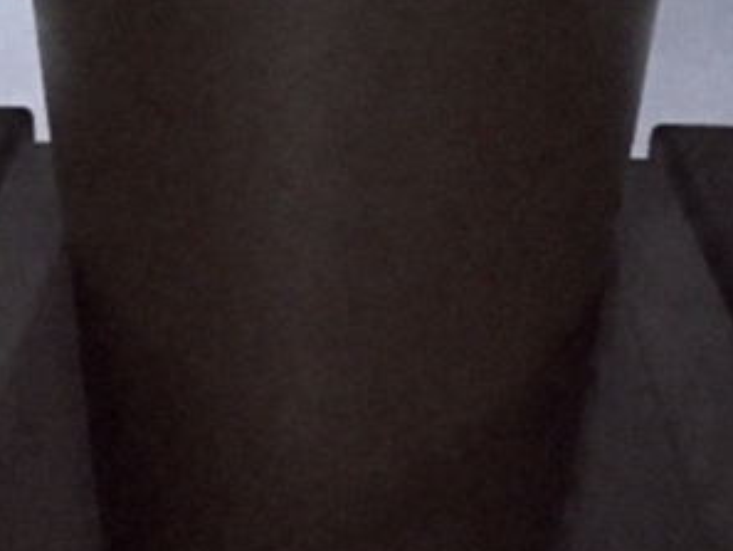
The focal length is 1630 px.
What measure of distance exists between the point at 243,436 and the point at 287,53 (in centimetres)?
1.4

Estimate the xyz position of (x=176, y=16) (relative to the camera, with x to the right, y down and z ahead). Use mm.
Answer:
(-5, -7, 42)

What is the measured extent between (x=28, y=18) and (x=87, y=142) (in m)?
0.136

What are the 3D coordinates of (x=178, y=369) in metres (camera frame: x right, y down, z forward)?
(-0.006, 0.003, 0.050)

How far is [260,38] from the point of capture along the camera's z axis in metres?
0.041

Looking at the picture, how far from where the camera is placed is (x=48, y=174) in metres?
0.058

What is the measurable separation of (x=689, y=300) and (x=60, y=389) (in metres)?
0.020

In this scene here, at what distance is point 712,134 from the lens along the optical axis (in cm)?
6.1

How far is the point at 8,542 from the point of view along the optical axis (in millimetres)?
44

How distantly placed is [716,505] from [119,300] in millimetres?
20

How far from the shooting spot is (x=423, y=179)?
44 millimetres

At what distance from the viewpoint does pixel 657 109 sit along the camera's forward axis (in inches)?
6.86

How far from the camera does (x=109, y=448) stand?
0.183 ft

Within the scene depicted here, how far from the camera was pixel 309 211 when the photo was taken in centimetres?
4.4

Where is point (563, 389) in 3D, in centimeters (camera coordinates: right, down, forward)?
(0.6, 0.4, 5.3)

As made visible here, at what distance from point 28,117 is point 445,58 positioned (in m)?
0.025

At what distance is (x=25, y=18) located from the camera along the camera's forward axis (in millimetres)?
178
